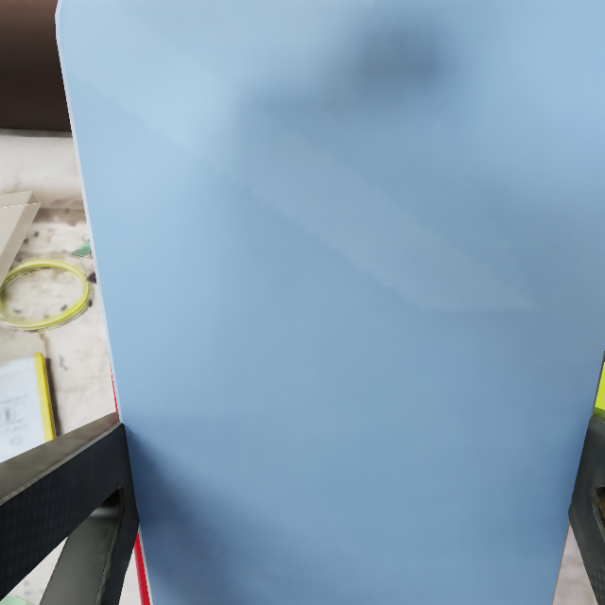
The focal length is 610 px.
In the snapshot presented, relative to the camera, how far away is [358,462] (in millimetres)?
101

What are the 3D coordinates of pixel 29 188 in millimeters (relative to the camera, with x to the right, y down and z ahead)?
(-130, -54, 293)

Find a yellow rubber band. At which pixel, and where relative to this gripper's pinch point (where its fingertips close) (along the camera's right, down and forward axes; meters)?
(86, 285), offset (-0.101, -0.031, 0.152)

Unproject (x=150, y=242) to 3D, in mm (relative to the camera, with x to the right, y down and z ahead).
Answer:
(-21, -8, 85)

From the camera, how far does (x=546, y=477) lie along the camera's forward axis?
4.08 inches

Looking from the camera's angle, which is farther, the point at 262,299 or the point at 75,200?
the point at 75,200

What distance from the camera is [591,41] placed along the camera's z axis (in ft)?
0.248

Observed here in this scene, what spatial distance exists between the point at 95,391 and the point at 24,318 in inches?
1.91

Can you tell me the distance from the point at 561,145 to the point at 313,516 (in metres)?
0.071

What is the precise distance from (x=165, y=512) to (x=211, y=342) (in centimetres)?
3.4

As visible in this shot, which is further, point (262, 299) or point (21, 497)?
point (262, 299)

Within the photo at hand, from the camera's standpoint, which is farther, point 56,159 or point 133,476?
point 56,159

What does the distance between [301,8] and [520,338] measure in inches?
2.19

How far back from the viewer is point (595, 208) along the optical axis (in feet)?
0.277

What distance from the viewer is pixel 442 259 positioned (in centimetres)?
8.7

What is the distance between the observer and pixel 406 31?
7.5cm

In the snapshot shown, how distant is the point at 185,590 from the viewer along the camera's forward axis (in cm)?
11.2

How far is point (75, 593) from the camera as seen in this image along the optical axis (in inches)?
3.47
